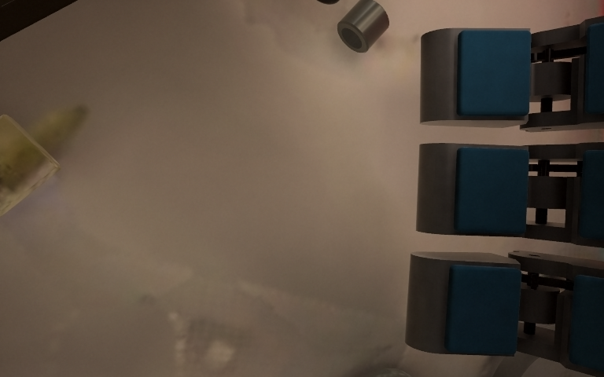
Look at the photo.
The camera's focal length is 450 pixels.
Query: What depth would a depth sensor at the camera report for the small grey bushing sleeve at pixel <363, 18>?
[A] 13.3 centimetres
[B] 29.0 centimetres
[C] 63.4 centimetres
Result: [A] 13.3 centimetres
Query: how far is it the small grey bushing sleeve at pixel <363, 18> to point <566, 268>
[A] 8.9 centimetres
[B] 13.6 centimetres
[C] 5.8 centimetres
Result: [A] 8.9 centimetres
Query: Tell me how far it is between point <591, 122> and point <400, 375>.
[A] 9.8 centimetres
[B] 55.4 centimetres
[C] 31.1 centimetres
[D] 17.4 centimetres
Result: [A] 9.8 centimetres
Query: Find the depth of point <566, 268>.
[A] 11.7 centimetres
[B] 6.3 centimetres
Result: [A] 11.7 centimetres
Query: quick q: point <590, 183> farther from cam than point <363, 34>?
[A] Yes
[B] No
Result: [B] No
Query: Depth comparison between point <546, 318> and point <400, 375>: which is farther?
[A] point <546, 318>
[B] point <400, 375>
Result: [B] point <400, 375>
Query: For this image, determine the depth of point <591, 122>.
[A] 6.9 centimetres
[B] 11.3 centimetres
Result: [B] 11.3 centimetres
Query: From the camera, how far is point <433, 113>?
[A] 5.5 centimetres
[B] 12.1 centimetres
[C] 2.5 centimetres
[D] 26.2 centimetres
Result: [B] 12.1 centimetres
